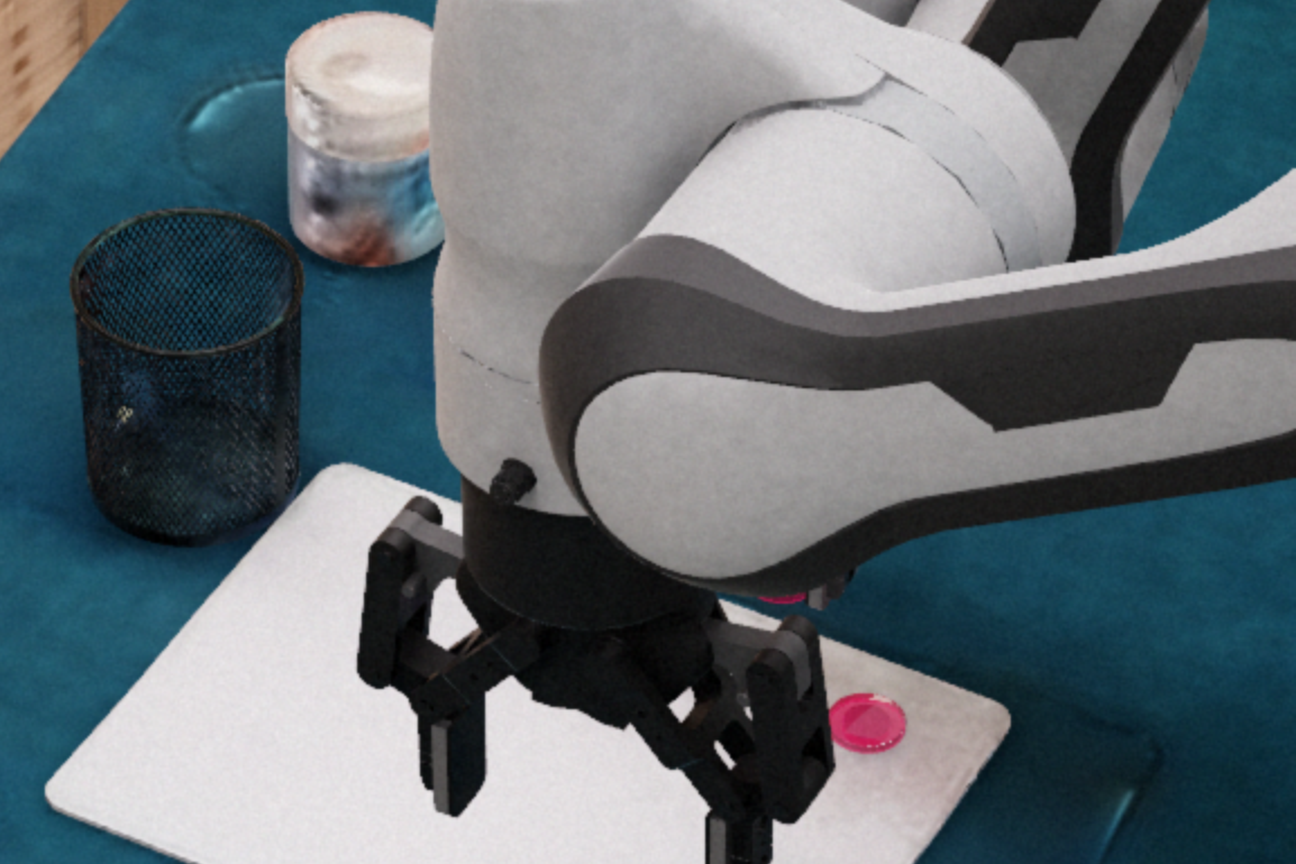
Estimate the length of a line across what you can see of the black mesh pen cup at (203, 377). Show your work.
Physical size ≈ 8.5 cm
Edge pixels: (81, 377), (300, 377)
Size in the image = 300 − 81 = 219 px
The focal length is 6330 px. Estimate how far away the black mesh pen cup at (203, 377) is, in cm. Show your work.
Distance from the camera = focal length × physical size ÷ size in the image = 6330 × 8.5 ÷ 219 = 245.7 cm
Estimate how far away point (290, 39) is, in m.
2.706
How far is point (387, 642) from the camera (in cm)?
189.5
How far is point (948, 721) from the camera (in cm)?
237.6
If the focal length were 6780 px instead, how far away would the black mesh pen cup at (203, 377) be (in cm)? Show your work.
Distance from the camera = focal length × physical size ÷ size in the image = 6780 × 8.5 ÷ 219 = 263.2 cm
